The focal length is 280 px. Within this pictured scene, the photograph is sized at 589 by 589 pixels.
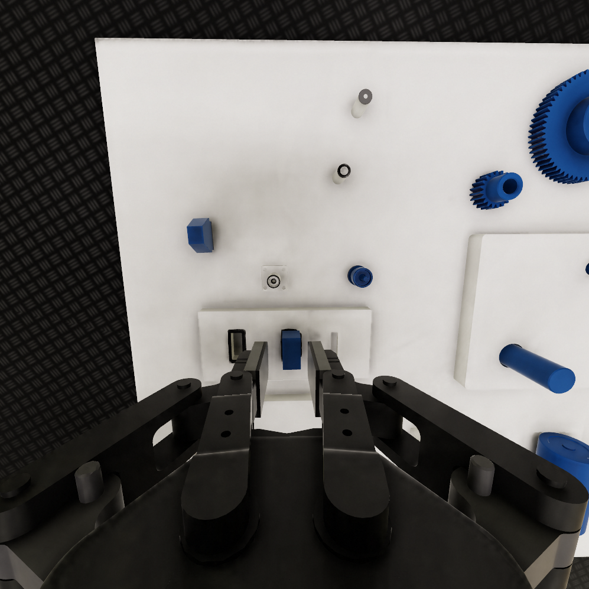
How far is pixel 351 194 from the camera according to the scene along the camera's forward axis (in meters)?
0.182

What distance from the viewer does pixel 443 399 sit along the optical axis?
0.694 feet

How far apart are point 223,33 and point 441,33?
0.133 metres

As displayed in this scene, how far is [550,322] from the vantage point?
189 millimetres

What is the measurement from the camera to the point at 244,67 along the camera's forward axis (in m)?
0.167

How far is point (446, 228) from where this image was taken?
188 millimetres

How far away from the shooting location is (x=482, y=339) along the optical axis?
189 millimetres

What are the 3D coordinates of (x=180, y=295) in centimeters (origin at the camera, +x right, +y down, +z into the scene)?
(-7.8, 0.1, 19.0)

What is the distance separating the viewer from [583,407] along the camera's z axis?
0.217 metres

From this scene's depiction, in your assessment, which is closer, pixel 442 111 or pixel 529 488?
pixel 529 488

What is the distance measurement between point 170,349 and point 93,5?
213mm

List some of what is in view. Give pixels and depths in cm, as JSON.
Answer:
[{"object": "small blue gear", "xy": [505, 190], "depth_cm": 17.3}, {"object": "blue peg", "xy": [542, 368], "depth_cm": 16.2}, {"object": "small blue block", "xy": [197, 233], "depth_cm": 15.8}, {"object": "small blue connector", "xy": [363, 275], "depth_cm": 17.8}]

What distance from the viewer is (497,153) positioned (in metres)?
0.181

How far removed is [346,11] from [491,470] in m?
0.235

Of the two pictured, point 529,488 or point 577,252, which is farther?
point 577,252

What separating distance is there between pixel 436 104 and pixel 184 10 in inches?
6.35

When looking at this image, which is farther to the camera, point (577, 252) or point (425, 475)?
point (577, 252)

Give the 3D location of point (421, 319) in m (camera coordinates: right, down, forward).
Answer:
(0.090, 0.018, 0.199)
